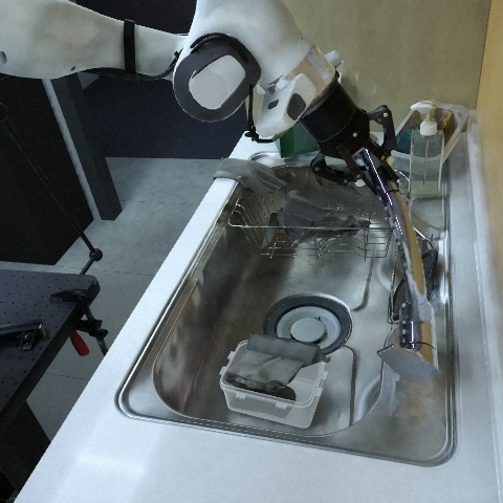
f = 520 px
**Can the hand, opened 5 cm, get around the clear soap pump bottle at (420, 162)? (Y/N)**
N

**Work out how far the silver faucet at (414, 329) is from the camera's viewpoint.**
~74.0 cm

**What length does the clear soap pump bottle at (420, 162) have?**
~14.3 cm

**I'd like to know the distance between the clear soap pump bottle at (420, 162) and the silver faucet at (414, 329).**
~48.8 cm

